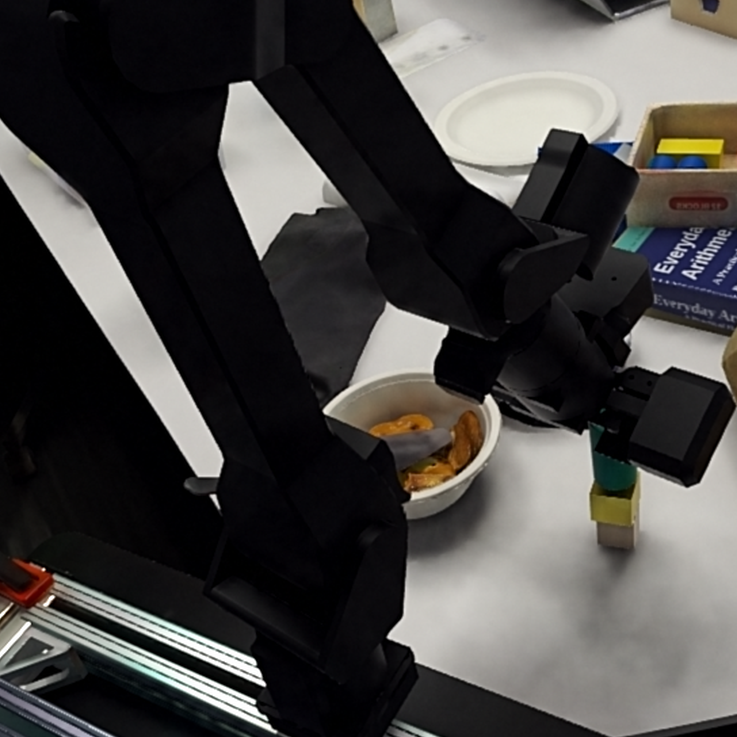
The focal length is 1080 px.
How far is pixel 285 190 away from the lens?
1.302 metres

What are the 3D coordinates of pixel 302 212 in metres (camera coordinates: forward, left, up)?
(1.254, 0.076, 0.181)

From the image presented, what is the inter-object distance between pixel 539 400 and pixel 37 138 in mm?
341

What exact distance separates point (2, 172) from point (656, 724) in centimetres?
117.9

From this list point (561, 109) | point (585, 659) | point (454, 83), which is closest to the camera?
point (585, 659)

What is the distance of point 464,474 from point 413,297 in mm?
302

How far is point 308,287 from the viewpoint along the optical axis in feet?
3.602

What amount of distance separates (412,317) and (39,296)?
4.572 feet

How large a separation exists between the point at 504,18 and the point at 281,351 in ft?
4.130

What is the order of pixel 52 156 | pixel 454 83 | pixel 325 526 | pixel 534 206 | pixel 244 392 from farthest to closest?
pixel 454 83 > pixel 534 206 > pixel 325 526 > pixel 244 392 > pixel 52 156

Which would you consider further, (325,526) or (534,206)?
(534,206)

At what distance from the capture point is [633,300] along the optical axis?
2.105ft

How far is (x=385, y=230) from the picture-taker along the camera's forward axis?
48.8 cm

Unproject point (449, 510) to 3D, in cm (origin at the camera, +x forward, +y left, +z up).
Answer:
(85.4, -6.4, -11.3)

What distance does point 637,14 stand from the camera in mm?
1483

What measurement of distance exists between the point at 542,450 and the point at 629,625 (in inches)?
7.29

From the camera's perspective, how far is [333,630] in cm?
47.5

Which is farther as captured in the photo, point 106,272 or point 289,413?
point 106,272

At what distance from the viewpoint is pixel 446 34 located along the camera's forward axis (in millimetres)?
1554

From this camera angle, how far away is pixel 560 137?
1.881 ft

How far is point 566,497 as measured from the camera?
840 mm

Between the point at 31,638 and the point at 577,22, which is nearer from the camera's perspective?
the point at 31,638

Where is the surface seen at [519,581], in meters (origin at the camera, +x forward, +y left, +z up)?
(0.787, -0.111, -0.156)
